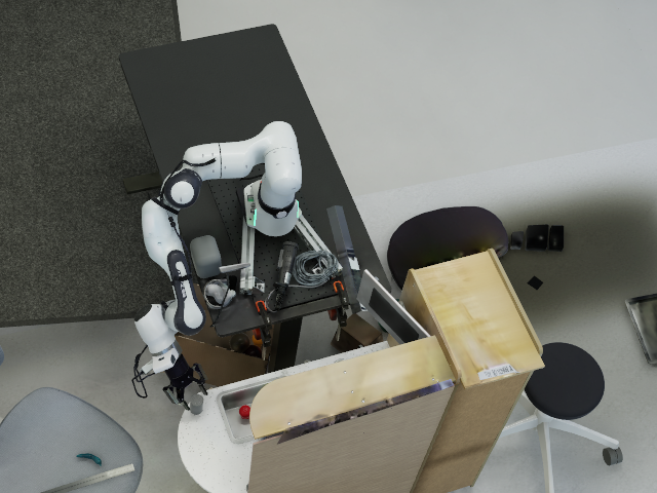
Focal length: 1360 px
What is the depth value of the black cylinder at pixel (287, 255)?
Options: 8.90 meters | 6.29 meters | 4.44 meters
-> 4.44 meters
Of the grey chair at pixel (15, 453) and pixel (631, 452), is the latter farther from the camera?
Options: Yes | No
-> Yes
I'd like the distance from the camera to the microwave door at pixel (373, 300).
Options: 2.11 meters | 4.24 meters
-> 4.24 meters
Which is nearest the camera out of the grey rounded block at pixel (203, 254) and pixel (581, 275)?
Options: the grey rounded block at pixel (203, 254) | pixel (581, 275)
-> the grey rounded block at pixel (203, 254)
